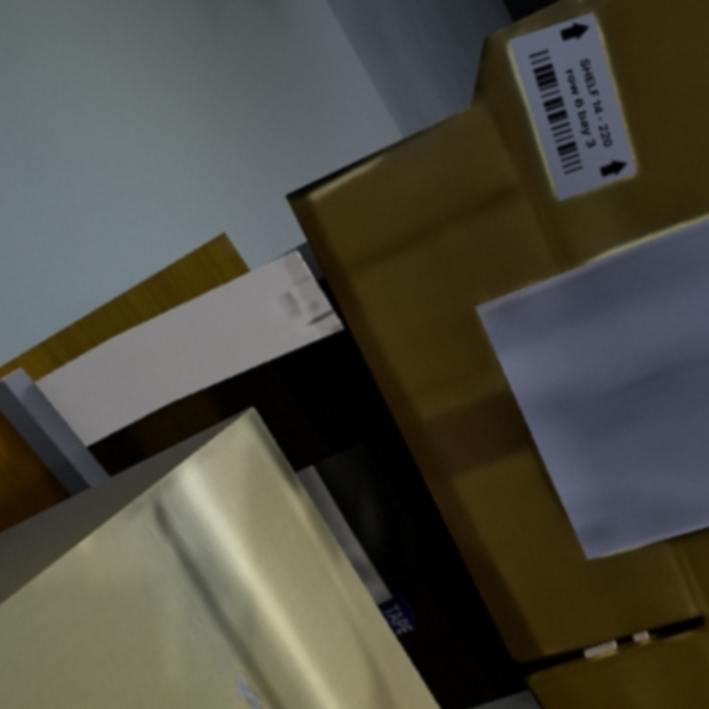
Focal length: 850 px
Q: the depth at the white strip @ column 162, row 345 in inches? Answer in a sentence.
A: I'd say 24.6in.
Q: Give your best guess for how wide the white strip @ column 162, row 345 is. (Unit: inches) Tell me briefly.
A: Approximately 2.4in.
